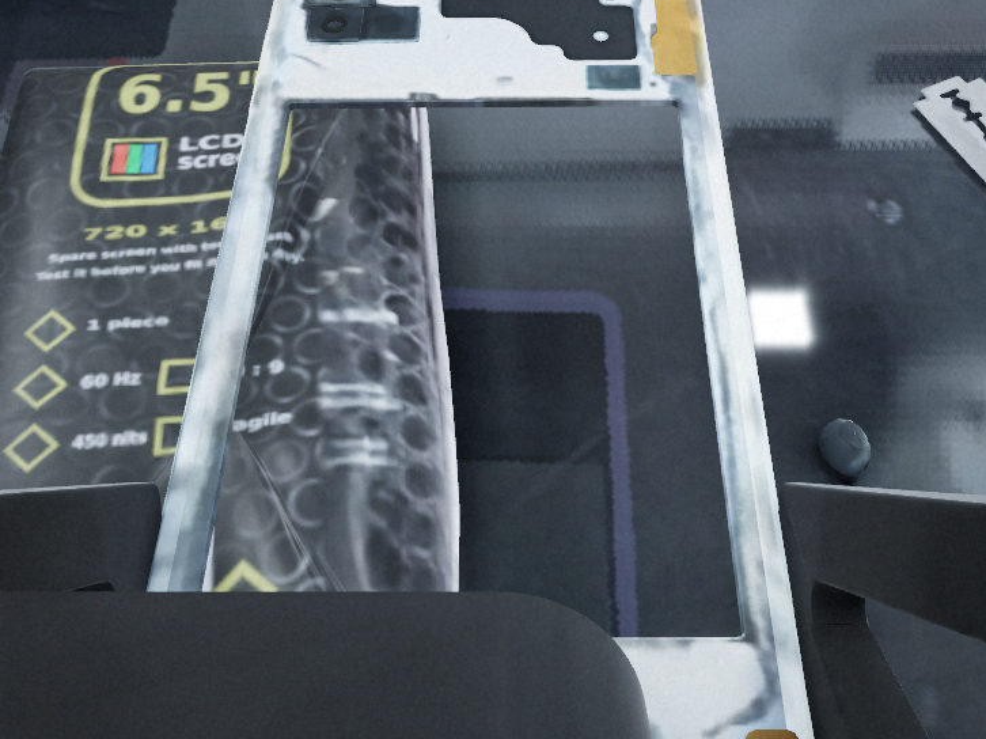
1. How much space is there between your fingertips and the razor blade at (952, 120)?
About 189 millimeters.
